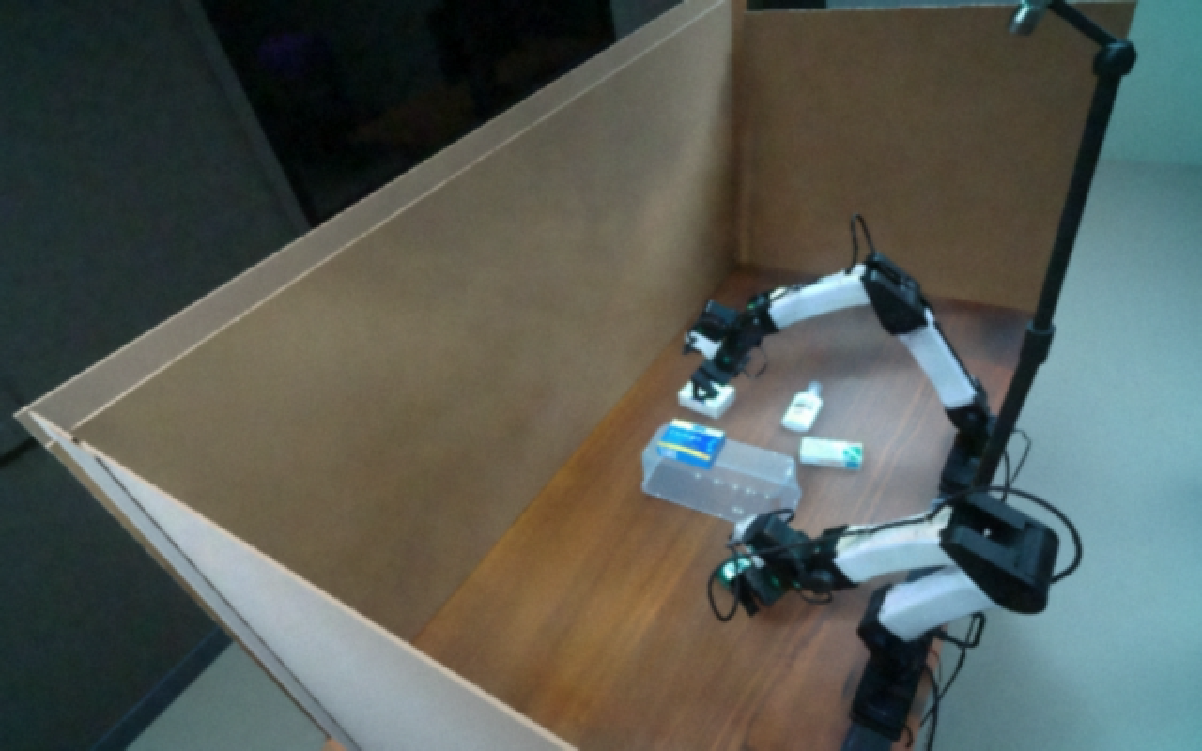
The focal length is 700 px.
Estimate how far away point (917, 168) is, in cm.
164.7
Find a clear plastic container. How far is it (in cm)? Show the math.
Location: (746, 472)
Endpoints: (642, 455), (798, 499)
Apparent span = √((798 - 642)² + (499 - 455)²) = 162 px
True span ≈ 31.9 cm
Distance from the camera = focal length × true span / apparent span = 700 × 31.9 / 162 = 137.8 cm
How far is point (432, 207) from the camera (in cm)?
105.3
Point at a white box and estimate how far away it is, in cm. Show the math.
Location: (838, 451)
Endpoints: (800, 449), (861, 456)
Apparent span = √((861 - 800)² + (456 - 449)²) = 61 px
True span ≈ 12.2 cm
Distance from the camera = focal length × true span / apparent span = 700 × 12.2 / 61 = 140.0 cm
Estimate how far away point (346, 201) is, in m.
2.250
